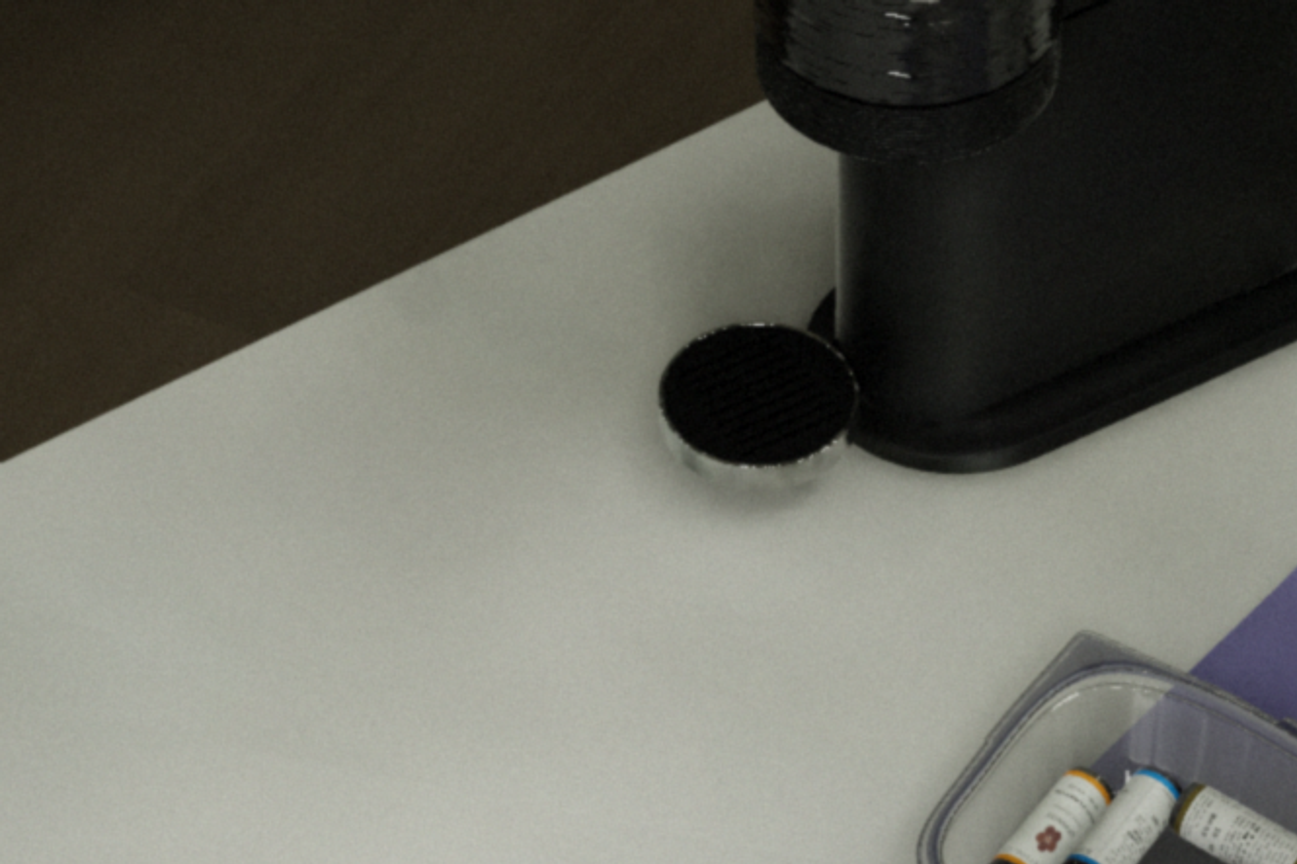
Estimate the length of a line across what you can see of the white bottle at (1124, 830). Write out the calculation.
Physical span ≈ 2.4 cm
Opposite edges: (1102, 813), (1148, 849)
Apparent span = √((1148 − 1102)² + (849 − 813)²) = 58 px
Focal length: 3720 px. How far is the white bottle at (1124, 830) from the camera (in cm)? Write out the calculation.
Depth = focal length × physical span ÷ apparent span = 3720 × 2.4 ÷ 58 = 153.9 cm
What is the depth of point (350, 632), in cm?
162.8
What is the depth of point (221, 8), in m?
3.02
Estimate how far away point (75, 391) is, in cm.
274.4
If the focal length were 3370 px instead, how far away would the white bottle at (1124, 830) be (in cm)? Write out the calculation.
Depth = focal length × physical span ÷ apparent span = 3370 × 2.4 ÷ 58 = 139.4 cm
